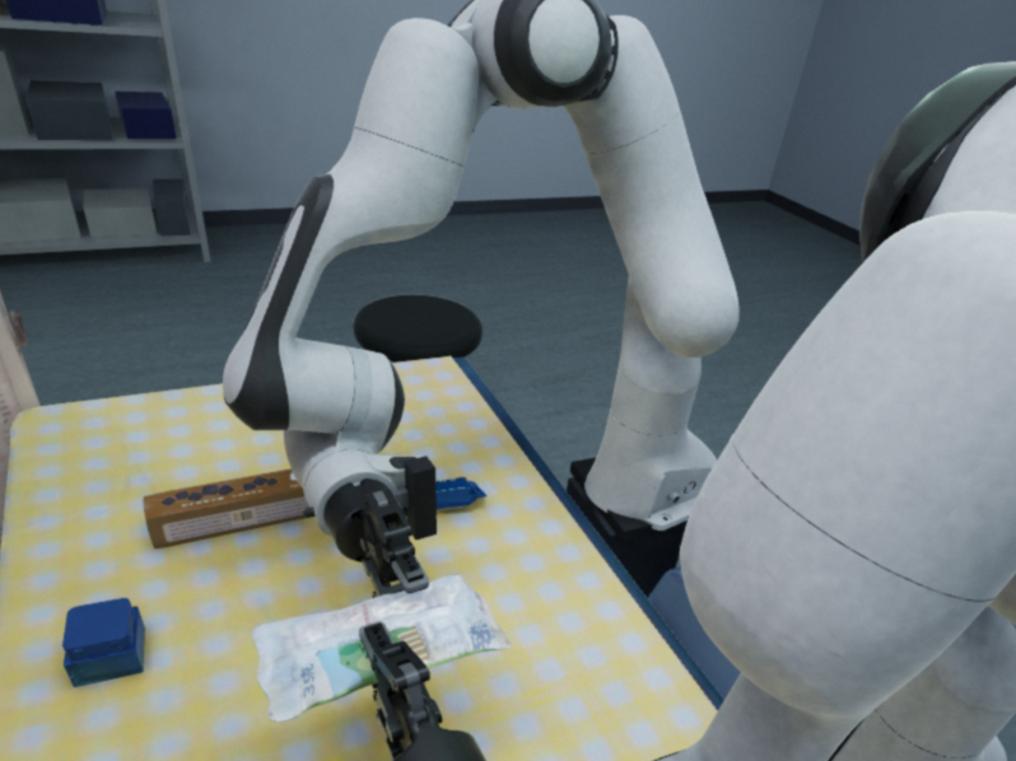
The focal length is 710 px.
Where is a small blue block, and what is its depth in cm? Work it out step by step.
Location: (107, 650)
Edges: (63, 648), (144, 634)
Apparent size = sqrt((144 - 63)**2 + (648 - 634)**2) = 82 px
Actual size ~ 8.3 cm
Distance = focal length * actual size / apparent size = 710 * 8.3 / 82 = 71.9 cm
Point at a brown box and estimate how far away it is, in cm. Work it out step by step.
Location: (250, 502)
Edges: (220, 481), (231, 532)
Apparent size = sqrt((231 - 220)**2 + (532 - 481)**2) = 52 px
Actual size ~ 6.9 cm
Distance = focal length * actual size / apparent size = 710 * 6.9 / 52 = 94.2 cm
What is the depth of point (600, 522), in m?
1.041
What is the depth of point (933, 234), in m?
0.224
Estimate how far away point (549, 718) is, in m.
0.767
